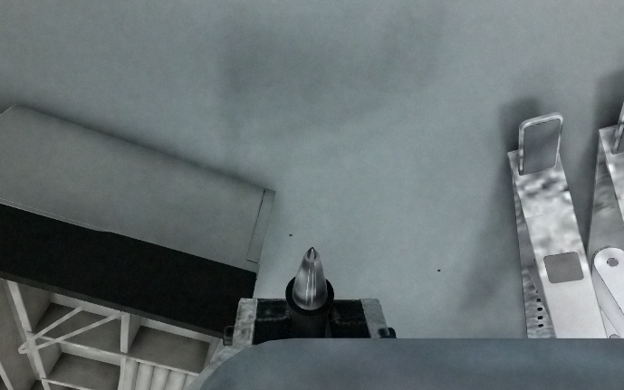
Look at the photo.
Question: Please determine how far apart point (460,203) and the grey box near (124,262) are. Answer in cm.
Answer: About 20.8 centimeters.

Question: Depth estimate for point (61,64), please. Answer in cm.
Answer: About 20.3 centimeters.

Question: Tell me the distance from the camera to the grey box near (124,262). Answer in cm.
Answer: About 17.7 centimeters.

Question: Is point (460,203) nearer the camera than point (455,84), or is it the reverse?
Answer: Point (455,84).

